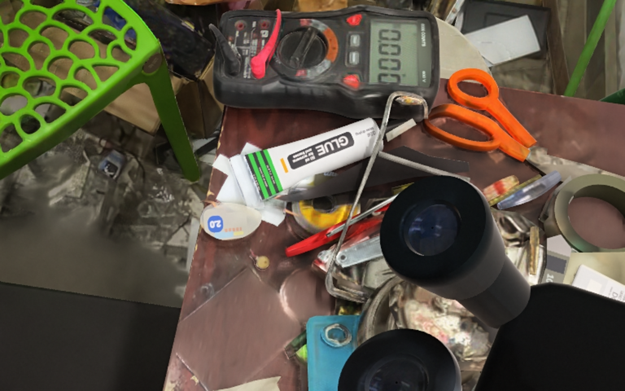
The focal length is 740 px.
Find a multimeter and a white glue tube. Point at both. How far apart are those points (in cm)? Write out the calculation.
Multimeter: at (351, 51), depth: about 60.1 cm
White glue tube: at (352, 138), depth: about 60.0 cm
Offset in the image plane: about 7.0 cm
Depth offset = 60.1 - 60.0 = 0.1 cm
Distance = sqrt(offset in the image plane^2 + depth offset^2) = sqrt(7.0^2 + 0.1^2) = 7.0 cm
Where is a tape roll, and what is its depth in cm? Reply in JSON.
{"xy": [598, 189], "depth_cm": 60.5}
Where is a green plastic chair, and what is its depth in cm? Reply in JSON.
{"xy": [154, 73], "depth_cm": 109.6}
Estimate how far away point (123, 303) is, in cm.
107.2
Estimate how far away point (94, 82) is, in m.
1.292
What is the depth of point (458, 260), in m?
0.240
